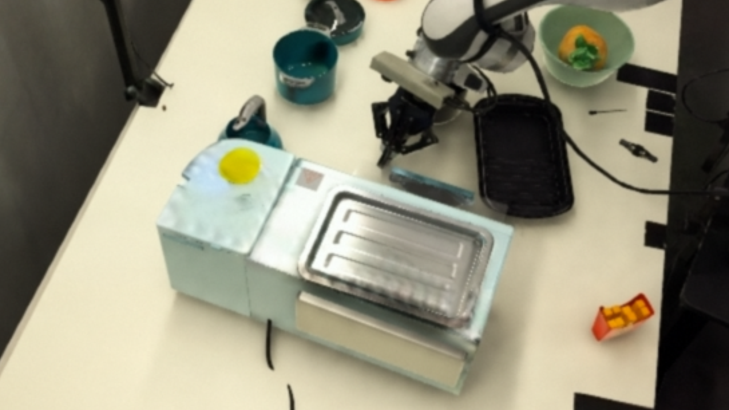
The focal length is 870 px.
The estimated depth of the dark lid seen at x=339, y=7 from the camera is 5 ft.
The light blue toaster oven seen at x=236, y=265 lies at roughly 4 ft from the camera.
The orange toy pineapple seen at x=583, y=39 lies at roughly 5 ft from the camera.
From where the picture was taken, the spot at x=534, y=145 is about 5 ft away.
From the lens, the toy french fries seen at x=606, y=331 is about 4 ft away.
